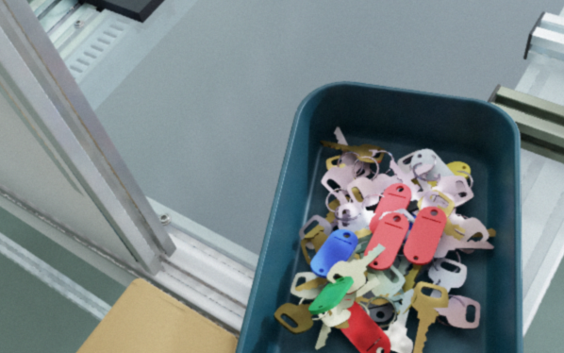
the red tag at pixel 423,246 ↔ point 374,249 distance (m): 0.034
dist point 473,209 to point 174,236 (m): 0.237
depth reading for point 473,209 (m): 0.493
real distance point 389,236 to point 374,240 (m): 0.011
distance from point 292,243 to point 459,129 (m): 0.157
